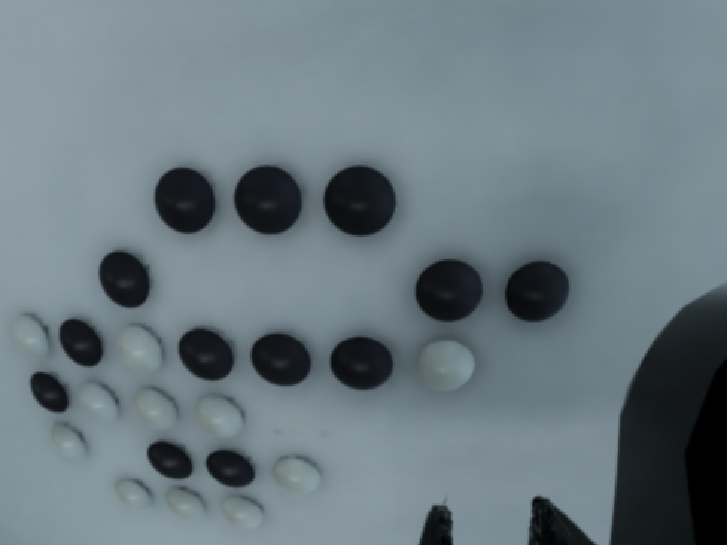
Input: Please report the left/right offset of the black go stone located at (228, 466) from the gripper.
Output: Left by 8.0 cm.
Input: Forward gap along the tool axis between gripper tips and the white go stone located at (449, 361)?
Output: 4.0 cm.
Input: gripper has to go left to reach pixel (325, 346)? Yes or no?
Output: Yes.
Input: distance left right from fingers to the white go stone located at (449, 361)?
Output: Left by 0.8 cm.
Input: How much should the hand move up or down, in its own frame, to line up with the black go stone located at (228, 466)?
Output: Down by 2.4 cm.
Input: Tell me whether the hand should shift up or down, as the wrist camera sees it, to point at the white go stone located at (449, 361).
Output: Up.
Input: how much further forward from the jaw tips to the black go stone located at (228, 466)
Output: 4.0 cm.
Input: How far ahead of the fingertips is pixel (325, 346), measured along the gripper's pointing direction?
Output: 4.6 cm.
